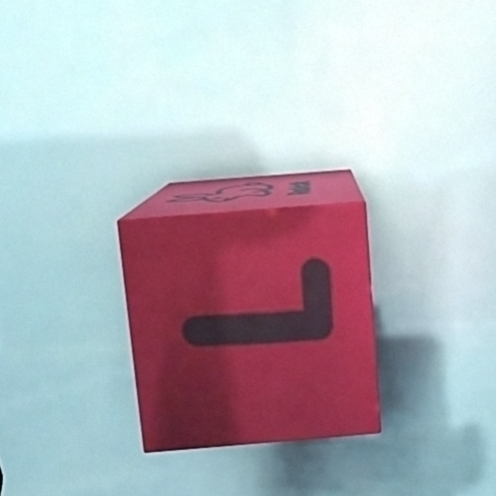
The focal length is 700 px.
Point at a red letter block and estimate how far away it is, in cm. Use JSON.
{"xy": [280, 325], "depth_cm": 14.1}
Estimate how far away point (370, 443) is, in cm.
19.8
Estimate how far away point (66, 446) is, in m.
0.195
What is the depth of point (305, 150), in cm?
18.6
